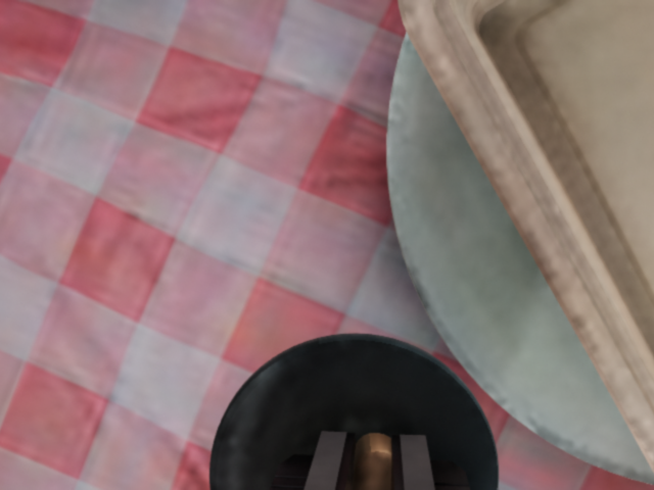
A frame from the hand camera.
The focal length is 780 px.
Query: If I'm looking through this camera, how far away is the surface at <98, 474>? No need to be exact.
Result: Looks like 27 cm.
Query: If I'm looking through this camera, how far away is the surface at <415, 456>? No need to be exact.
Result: Looks like 14 cm.
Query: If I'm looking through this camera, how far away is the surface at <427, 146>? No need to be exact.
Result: Looks like 23 cm.
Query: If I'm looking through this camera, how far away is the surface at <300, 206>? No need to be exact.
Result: Looks like 25 cm.
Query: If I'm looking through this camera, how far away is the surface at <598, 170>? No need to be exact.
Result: Looks like 22 cm.
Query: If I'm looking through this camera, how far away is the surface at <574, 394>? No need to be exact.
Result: Looks like 23 cm.
